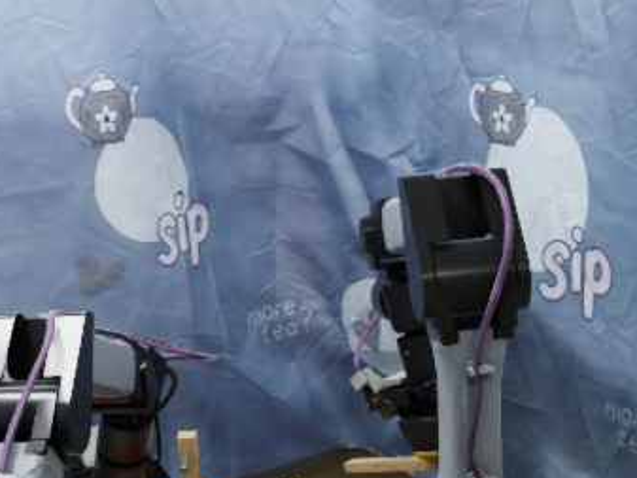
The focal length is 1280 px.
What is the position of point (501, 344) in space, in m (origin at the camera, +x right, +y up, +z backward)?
(0.152, -0.088, -1.052)

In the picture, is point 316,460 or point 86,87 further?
point 316,460

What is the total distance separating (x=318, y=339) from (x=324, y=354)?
23mm

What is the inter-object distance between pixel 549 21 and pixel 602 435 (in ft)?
1.37

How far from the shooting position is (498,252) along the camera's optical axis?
1.04 m

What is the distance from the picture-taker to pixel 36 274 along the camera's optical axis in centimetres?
141.2

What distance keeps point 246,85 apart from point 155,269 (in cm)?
23.9

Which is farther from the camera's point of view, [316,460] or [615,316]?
[316,460]

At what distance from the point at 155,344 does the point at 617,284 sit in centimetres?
46.5

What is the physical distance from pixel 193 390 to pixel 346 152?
34.0 centimetres

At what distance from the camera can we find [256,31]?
151.1 cm

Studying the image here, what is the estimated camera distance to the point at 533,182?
4.272 ft

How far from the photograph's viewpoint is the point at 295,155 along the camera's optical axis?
1.54 metres

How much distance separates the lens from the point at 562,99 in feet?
4.13

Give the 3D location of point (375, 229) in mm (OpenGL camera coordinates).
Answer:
(57, 9, -1284)

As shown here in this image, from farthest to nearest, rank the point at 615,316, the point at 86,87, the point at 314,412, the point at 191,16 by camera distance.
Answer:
the point at 314,412 → the point at 191,16 → the point at 86,87 → the point at 615,316

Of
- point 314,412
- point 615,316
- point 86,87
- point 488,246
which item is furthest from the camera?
point 314,412

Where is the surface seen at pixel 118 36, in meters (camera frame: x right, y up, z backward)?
(-0.217, 0.219, -1.410)

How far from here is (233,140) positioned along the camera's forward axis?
153.2 centimetres

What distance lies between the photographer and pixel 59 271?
4.657 feet

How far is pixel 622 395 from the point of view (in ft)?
4.09

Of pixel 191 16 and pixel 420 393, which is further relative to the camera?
pixel 191 16

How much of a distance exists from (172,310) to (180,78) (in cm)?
26.7
